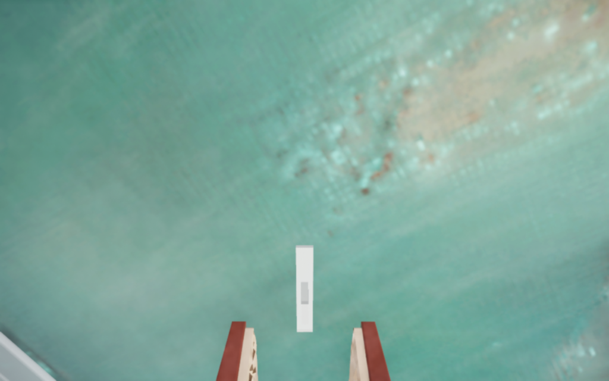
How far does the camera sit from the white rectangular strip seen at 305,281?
15.3 centimetres

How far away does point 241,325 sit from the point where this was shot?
12.2 centimetres

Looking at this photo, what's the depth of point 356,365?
11.3 centimetres

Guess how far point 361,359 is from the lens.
11.3 centimetres

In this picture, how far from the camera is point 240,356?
11.3 centimetres

